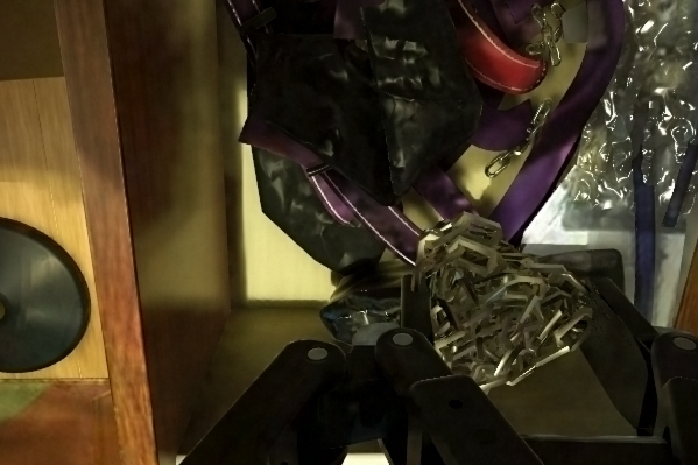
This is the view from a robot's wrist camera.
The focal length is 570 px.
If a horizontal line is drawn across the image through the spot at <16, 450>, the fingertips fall above it.
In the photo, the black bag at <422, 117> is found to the left of the gripper.
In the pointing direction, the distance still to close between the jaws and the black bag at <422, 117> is 171 mm.
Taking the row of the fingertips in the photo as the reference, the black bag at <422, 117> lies above it.
